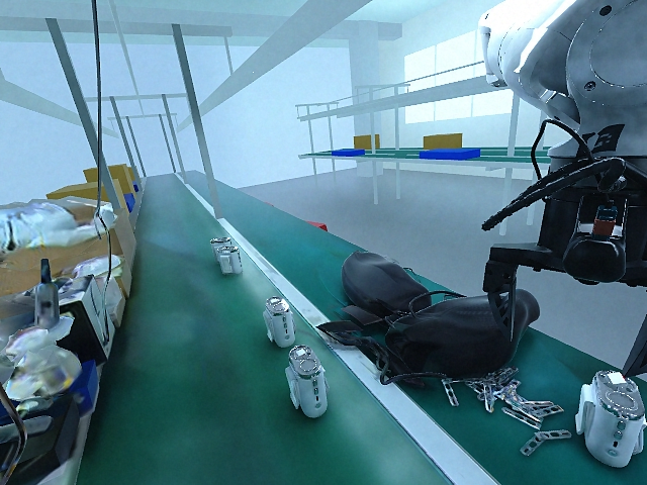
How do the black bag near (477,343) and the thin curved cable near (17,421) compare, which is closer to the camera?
the thin curved cable

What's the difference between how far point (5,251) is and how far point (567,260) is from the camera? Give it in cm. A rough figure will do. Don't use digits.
fifty centimetres

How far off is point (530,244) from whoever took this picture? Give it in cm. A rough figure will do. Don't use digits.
thirty centimetres

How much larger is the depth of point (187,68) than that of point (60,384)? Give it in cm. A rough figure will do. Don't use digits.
ninety-six centimetres

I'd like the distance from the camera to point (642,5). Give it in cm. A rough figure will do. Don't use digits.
nineteen centimetres

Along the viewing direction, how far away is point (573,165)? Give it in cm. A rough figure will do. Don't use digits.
twenty-three centimetres

